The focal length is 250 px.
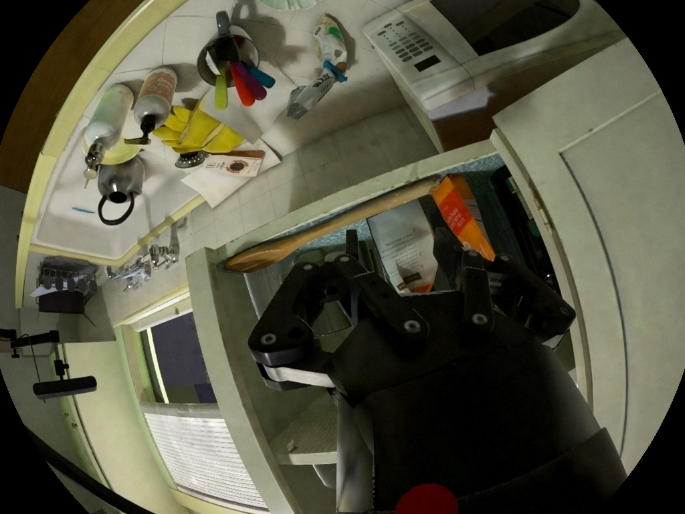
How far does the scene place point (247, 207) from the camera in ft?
2.24

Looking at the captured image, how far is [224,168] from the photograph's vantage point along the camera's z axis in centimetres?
61.1

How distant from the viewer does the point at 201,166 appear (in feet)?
1.90

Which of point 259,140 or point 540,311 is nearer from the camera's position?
point 540,311

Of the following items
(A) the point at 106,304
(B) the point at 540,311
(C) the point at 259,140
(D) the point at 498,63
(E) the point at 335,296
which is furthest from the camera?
(A) the point at 106,304

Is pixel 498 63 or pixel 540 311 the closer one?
pixel 540 311

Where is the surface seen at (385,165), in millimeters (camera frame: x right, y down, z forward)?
(108, -228, 586)

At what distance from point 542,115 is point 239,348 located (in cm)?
49.0

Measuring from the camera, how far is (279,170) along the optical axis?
670 mm

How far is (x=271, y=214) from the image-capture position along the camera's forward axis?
65.3cm

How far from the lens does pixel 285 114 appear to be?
0.52m

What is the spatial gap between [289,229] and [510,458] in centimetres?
29.8

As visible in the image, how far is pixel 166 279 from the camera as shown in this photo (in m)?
0.75

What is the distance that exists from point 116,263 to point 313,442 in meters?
1.21

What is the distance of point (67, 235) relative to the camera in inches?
22.71

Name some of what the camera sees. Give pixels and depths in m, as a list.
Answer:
- orange-red spoon [241, 90]: 0.307 m
- plastic bag [298, 102]: 0.335 m
- soap bottle [152, 96]: 0.245 m
- wooden utensil [275, 248]: 0.308 m
- white printed paper package [238, 162]: 0.597 m

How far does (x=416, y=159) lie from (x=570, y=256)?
1.544 feet

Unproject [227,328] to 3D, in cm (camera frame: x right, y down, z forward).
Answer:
(-15.1, 9.5, 29.4)
